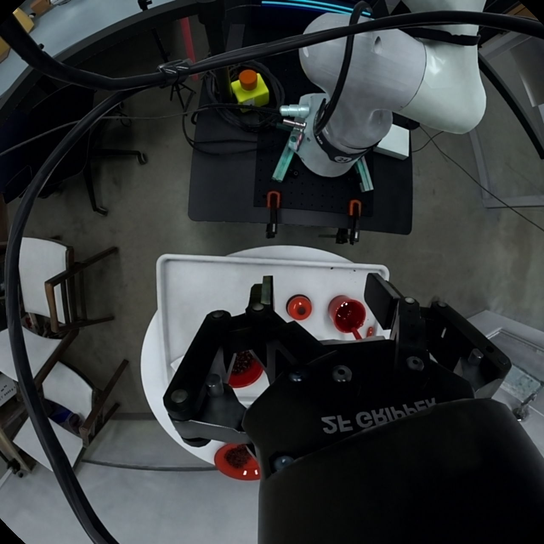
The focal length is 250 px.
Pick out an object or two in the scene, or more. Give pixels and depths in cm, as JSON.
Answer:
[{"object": "emergency stop box", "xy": [253, 91], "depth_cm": 47.1}, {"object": "armchair", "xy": [37, 295], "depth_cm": 94.8}]

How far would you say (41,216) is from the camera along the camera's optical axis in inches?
47.77

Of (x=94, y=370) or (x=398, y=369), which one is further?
(x=94, y=370)

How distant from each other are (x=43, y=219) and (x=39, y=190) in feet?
6.30

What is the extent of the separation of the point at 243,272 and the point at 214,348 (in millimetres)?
575

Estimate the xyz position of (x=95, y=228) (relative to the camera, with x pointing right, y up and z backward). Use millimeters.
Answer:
(-1085, 268, -1277)

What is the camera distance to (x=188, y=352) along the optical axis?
0.09 m

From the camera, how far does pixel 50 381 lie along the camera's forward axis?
99.3 centimetres

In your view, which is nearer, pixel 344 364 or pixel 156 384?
pixel 344 364

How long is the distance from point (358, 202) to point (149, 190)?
118.7 centimetres

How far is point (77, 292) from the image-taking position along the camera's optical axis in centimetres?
132.1

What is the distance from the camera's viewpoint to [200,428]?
68 mm

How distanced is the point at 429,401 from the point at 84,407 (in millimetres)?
1672

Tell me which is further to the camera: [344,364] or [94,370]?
[94,370]

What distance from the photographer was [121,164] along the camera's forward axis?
1.24 m

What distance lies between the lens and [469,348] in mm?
85

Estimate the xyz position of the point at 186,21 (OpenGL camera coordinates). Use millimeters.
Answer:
(-356, 1041, -636)

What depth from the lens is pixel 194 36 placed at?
1.13m
